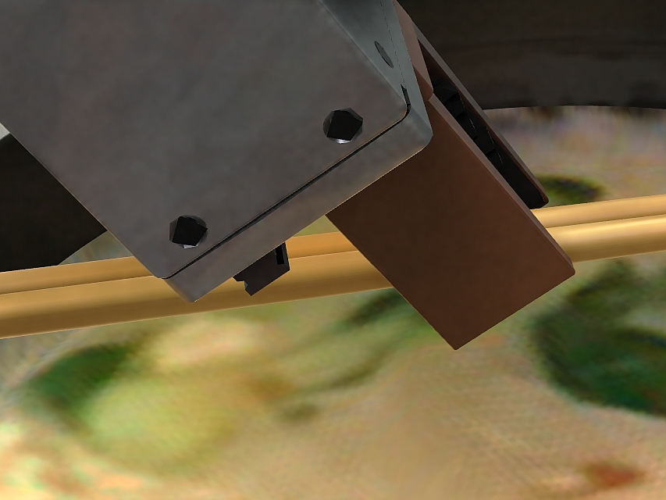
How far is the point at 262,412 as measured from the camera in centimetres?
44.5

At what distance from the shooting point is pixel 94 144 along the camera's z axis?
0.900ft

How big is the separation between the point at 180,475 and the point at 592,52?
161mm

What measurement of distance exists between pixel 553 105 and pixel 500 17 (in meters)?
0.03

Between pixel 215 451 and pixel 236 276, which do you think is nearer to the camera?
pixel 236 276

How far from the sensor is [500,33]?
514 mm

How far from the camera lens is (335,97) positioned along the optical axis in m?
0.28

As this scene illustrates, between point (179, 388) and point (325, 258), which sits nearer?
point (325, 258)

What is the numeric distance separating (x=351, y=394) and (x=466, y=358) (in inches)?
1.06

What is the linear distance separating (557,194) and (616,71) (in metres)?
0.04

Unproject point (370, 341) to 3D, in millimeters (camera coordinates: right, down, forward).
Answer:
(8, 21, 463)

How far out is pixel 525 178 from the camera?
1.253 ft

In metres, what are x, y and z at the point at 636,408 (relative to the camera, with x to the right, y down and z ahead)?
(0.066, 0.035, 0.446)

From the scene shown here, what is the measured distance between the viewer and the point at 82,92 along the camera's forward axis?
27.0 cm

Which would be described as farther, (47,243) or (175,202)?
(47,243)

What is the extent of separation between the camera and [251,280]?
292 mm

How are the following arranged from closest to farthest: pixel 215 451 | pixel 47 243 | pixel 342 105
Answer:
1. pixel 342 105
2. pixel 215 451
3. pixel 47 243

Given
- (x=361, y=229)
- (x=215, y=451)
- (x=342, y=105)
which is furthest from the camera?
(x=215, y=451)

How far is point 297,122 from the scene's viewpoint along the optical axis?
0.906ft

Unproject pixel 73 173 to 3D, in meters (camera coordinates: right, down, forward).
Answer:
(-0.035, -0.010, 0.277)

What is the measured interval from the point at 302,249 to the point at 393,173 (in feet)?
0.12

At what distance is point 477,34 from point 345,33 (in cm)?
24.7

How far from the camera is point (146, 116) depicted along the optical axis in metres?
0.27
